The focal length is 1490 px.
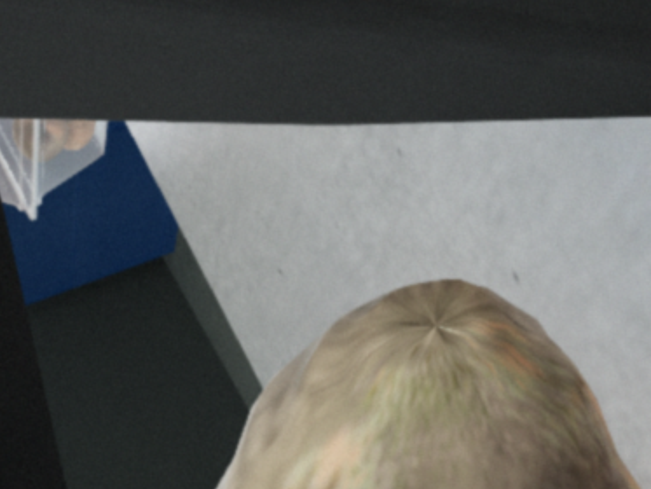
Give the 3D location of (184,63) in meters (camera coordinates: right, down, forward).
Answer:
(-0.007, -0.008, 0.070)

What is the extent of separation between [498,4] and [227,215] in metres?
0.680

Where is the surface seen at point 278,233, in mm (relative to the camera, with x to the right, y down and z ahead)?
(-22, -5, 696)

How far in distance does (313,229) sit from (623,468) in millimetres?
575

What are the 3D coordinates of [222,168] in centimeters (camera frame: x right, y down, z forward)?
(-5.0, -3.7, 73.2)

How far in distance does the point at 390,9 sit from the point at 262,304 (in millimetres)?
680

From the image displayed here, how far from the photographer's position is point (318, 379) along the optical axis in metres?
0.085

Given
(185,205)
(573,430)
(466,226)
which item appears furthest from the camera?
(185,205)

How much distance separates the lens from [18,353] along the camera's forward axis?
0.519ft

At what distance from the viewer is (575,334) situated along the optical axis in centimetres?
49.4

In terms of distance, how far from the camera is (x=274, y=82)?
71mm

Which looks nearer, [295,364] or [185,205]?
[295,364]

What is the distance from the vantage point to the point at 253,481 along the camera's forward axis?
0.087 meters

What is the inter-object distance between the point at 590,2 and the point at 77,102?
0.025 meters

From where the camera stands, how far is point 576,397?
0.082 metres

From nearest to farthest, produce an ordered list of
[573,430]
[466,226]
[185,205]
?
[573,430], [466,226], [185,205]

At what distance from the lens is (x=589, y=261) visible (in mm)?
472

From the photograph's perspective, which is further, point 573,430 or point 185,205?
point 185,205

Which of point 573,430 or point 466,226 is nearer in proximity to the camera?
point 573,430

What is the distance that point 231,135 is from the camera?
0.707m

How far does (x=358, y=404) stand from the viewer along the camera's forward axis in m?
0.081

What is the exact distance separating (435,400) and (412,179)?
48.3 centimetres
